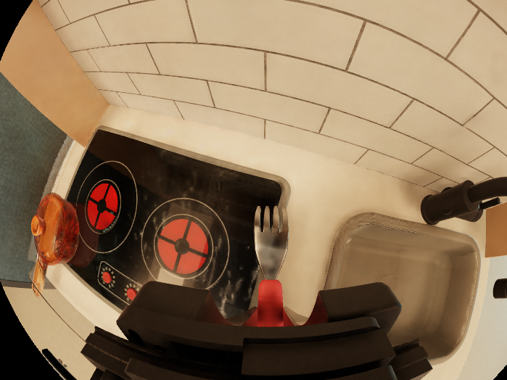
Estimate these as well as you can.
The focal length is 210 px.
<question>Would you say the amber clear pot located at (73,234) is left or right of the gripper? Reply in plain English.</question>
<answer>For the amber clear pot located at (73,234), it's left.</answer>
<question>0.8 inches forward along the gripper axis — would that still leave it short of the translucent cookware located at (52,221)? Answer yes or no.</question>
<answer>no</answer>
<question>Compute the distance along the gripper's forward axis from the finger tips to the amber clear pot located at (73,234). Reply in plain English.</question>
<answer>0.9 inches in the pointing direction.</answer>
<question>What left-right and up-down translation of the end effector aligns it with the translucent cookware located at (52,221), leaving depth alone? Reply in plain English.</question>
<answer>9.4 inches left and 2.0 inches up.</answer>
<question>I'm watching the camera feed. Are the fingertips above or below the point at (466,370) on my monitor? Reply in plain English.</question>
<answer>In the photo, the fingertips are above the point at (466,370).</answer>
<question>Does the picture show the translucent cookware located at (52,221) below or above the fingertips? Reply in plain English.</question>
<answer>The translucent cookware located at (52,221) appears above the fingertips in the picture.</answer>
